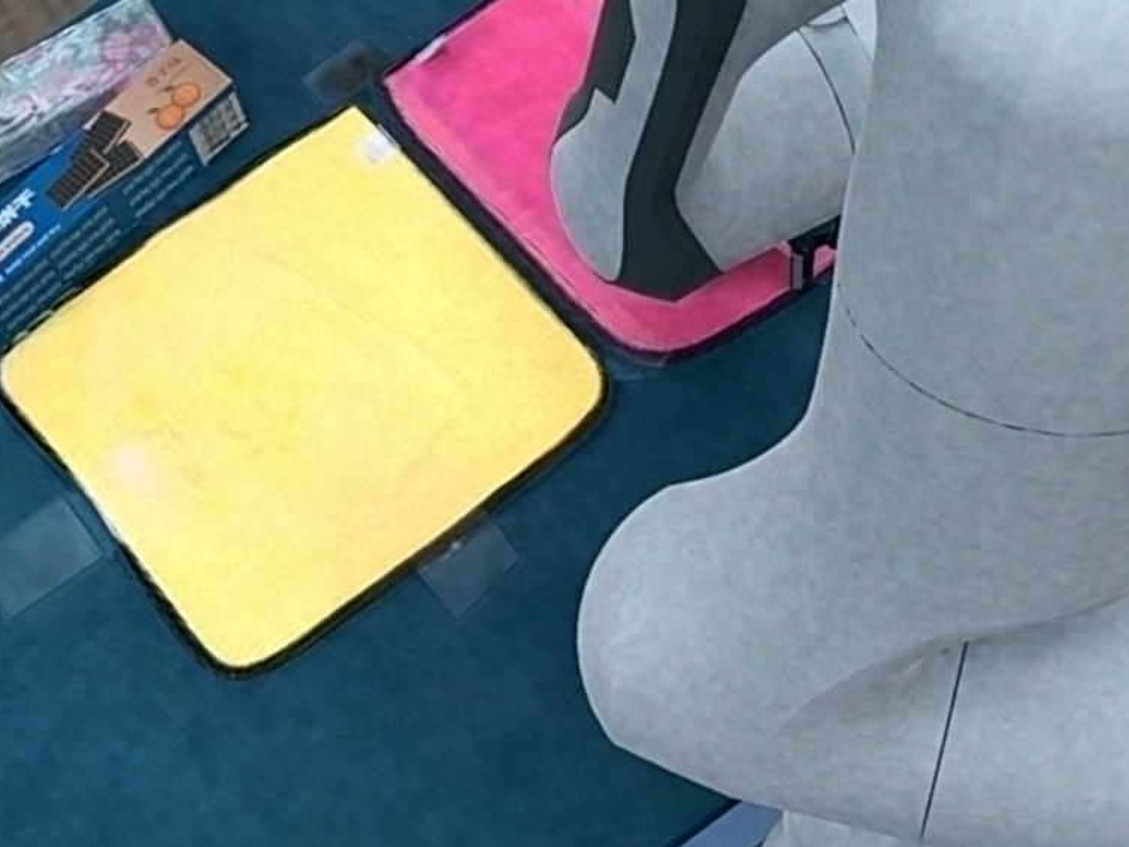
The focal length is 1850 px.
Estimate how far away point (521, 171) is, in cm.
115.5
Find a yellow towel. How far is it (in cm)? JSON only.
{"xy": [278, 363], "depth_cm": 112.9}
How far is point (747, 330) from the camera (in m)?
1.08
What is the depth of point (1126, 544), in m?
0.47
